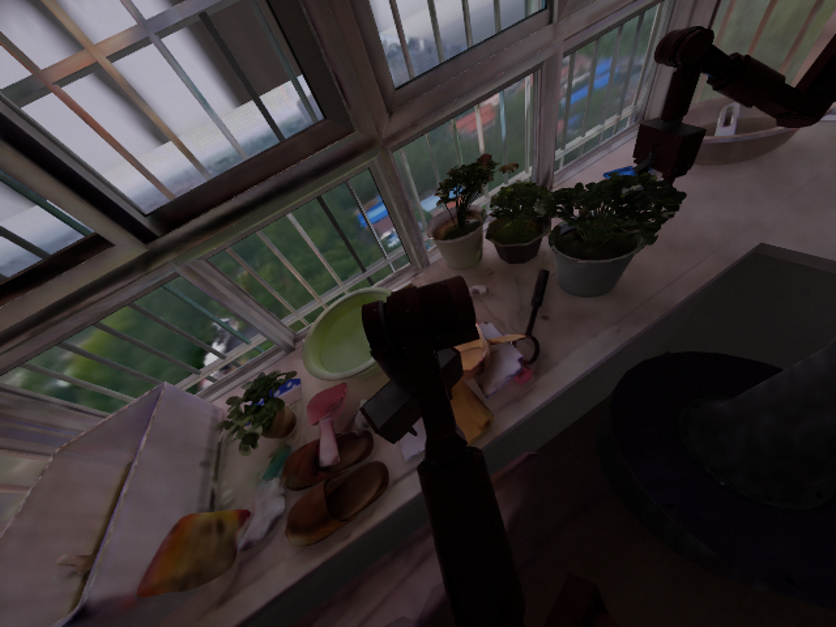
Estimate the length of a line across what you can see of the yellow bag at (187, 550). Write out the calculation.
Real size ≈ 14.9 cm
Opposite edges: (165, 536), (224, 572)
Apparent size = √((224 - 165)² + (572 - 536)²) = 69 px
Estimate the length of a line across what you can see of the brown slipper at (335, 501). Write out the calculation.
Real size ≈ 10.4 cm
Opposite edges: (322, 482), (349, 522)
Apparent size = √((349 - 322)² + (522 - 482)²) = 48 px
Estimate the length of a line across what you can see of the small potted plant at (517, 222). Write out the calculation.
Real size ≈ 27.9 cm
Opposite edges: (516, 263), (519, 180)
Apparent size = √((519 - 516)² + (263 - 180)²) = 83 px
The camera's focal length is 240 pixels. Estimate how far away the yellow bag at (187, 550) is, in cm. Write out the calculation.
Depth = focal length × real size / apparent size = 240 × 14.9 / 69 = 51.8 cm
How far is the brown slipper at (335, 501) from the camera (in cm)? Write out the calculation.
Depth = focal length × real size / apparent size = 240 × 10.4 / 48 = 52.0 cm
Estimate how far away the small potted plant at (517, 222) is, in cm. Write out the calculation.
Depth = focal length × real size / apparent size = 240 × 27.9 / 83 = 80.7 cm
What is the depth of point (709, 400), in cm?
69.5
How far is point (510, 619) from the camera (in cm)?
16.7
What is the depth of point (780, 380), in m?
0.459
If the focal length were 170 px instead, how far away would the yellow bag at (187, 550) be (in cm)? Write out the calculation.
Depth = focal length × real size / apparent size = 170 × 14.9 / 69 = 36.7 cm
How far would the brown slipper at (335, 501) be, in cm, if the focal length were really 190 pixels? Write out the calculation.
Depth = focal length × real size / apparent size = 190 × 10.4 / 48 = 41.2 cm
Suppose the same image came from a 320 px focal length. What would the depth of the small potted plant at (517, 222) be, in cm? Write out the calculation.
Depth = focal length × real size / apparent size = 320 × 27.9 / 83 = 107.6 cm
